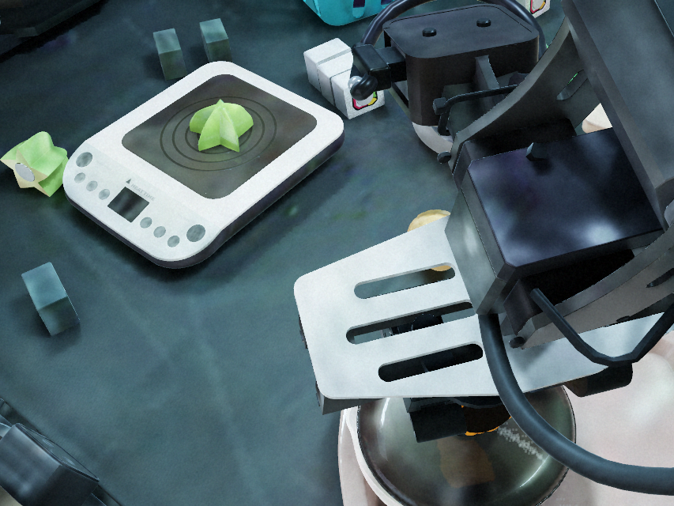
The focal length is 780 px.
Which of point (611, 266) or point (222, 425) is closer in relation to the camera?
point (611, 266)

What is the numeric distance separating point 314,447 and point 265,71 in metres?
0.38

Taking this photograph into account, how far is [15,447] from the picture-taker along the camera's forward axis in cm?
41.2

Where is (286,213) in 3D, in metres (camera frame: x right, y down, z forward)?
(-0.038, -0.030, 0.583)

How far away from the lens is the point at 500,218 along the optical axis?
18.0cm

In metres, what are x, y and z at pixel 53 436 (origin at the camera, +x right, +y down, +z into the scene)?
(-0.169, 0.109, 0.468)

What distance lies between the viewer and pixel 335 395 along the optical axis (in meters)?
0.24

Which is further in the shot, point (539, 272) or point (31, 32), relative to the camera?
point (31, 32)

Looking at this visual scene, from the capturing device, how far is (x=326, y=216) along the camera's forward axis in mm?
578

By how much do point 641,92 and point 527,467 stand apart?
0.28m

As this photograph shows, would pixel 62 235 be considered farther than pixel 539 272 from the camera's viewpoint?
Yes

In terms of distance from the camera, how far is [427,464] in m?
0.39

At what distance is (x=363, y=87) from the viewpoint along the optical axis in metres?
0.26

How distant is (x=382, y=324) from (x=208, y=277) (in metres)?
0.29

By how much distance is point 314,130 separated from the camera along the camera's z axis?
0.59 metres

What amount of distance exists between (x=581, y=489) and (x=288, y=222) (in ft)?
0.90

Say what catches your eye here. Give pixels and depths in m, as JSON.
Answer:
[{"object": "green star shaped toy", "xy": [215, 117], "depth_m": 0.577}, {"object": "white rectangular block", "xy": [331, 70], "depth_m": 0.645}, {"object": "dark green block", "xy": [51, 295], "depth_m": 0.504}, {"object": "white toy stove", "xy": [167, 202], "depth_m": 0.552}]

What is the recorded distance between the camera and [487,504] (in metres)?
0.38
